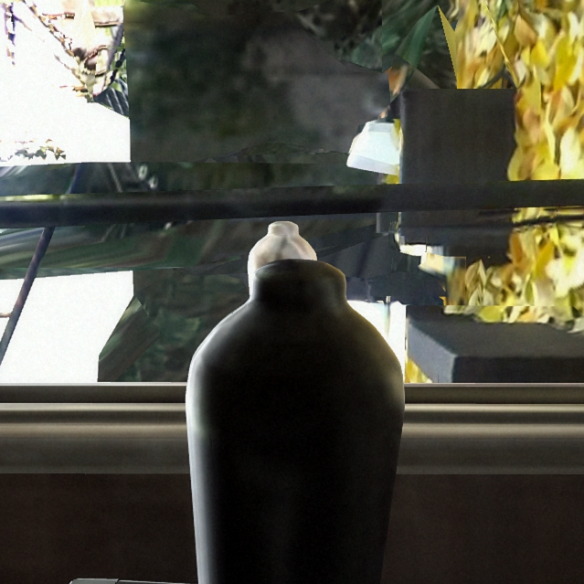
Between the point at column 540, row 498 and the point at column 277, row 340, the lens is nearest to the point at column 277, row 340.
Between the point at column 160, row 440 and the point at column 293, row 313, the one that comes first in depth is the point at column 293, row 313.
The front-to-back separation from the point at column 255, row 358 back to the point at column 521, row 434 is 7.3 cm.
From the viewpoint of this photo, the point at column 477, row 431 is 13.7 cm away.
